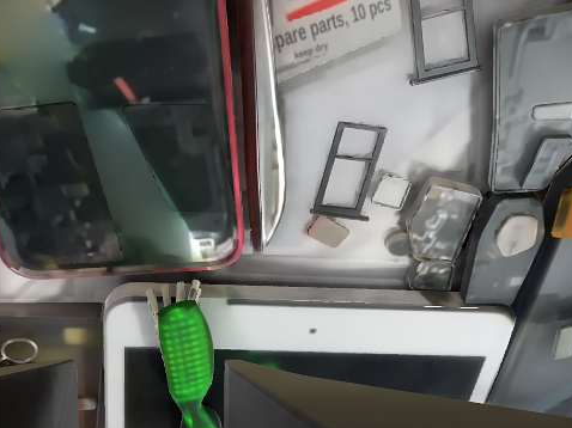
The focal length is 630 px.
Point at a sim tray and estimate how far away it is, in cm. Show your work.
Location: (469, 28)
Edges: (445, 9), (445, 78)
Apparent size = 78 - 9 = 69 px
True size ~ 1.9 cm
Depth = focal length * true size / apparent size = 630 * 1.9 / 69 = 17.3 cm
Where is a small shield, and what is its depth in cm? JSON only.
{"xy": [395, 193], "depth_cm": 19.8}
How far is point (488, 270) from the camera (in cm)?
20.0
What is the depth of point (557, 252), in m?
0.192
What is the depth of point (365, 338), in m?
0.213
